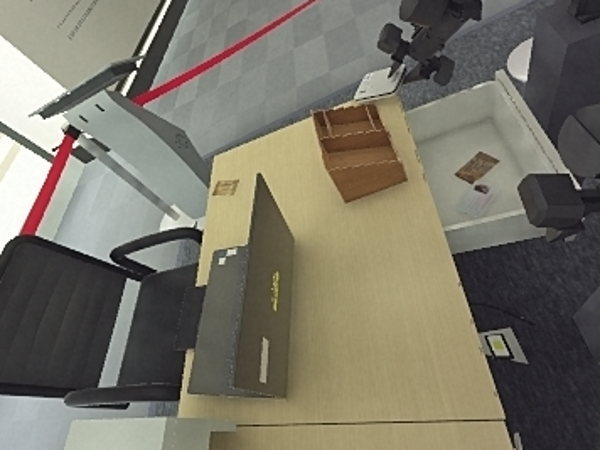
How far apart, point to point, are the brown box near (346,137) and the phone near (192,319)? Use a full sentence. As the crow flies, the brown box near (346,137) to the phone near (192,319) is 0.541 meters.
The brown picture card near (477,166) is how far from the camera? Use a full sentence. The camera sees the brown picture card near (477,166) at a depth of 0.790 meters.
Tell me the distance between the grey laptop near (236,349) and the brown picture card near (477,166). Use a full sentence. Measured in 3D, the distance from the grey laptop near (236,349) to the brown picture card near (477,166) is 0.702 meters.
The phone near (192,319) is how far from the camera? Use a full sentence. From where the picture was taken, the phone near (192,319) is about 0.741 meters away.
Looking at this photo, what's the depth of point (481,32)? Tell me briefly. From the lens, point (481,32) is about 1.801 meters away.
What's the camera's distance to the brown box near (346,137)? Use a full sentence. The distance from the camera to the brown box near (346,137) is 0.694 meters.
